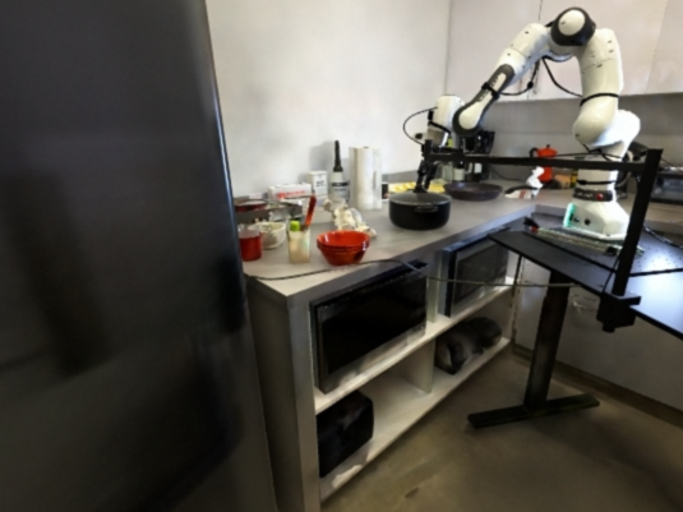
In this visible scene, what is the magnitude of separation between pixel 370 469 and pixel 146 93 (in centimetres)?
148.9

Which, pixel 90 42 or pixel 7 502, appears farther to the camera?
pixel 7 502

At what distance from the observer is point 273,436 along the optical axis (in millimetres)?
1205

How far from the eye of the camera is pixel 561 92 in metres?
1.921

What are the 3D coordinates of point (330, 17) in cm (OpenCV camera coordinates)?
(-4.8, -109.3, 172.1)

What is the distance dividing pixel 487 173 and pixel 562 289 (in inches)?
52.87

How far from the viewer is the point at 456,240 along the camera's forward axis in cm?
139.0

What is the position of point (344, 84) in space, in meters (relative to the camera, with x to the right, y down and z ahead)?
(0.017, -0.851, 1.863)

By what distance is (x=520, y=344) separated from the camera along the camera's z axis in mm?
2096

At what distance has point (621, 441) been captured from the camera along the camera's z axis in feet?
5.159

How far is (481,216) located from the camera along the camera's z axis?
1612 mm

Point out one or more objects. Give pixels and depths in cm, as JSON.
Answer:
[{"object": "spray bottle", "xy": [335, 184], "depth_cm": 183.2}, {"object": "microwave", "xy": [359, 342], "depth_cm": 121.7}, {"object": "black pot", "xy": [439, 213], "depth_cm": 137.8}]

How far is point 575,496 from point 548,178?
64.97 inches

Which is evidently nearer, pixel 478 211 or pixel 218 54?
pixel 218 54

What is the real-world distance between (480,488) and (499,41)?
7.358 ft

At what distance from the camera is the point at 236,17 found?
1.453 meters

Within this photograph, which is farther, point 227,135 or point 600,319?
point 227,135

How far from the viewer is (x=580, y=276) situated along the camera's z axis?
102.8cm
